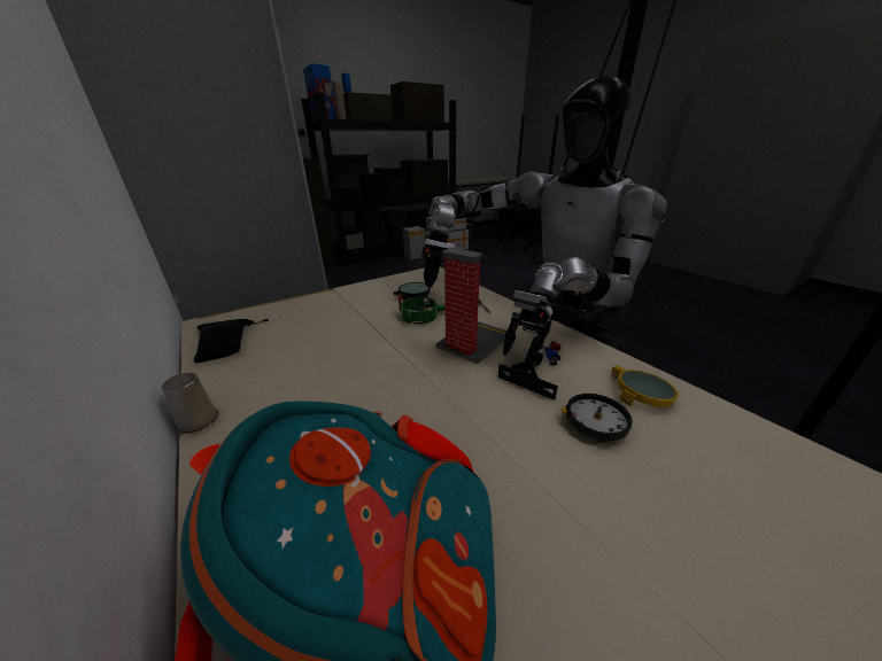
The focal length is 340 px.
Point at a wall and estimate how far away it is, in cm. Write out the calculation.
Location: (464, 305)
Edge pixels: (469, 360), (477, 252)
Apparent size = √((477 − 469)² + (360 − 252)²) = 108 px
True size ≈ 22.5 cm
Distance from the camera = focal length × true size / apparent size = 340 × 22.5 / 108 = 70.8 cm
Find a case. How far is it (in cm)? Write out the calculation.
Location: (432, 315)
Edge pixels: (399, 309), (437, 312)
Apparent size = √((437 − 399)² + (312 − 309)²) = 38 px
True size ≈ 9.7 cm
Distance from the camera = focal length × true size / apparent size = 340 × 9.7 / 38 = 86.8 cm
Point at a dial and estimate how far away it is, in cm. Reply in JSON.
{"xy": [603, 419], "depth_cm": 54.2}
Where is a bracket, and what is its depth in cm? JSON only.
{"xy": [520, 378], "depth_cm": 63.2}
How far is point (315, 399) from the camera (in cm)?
61.5
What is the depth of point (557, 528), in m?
0.405
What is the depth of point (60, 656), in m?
0.202
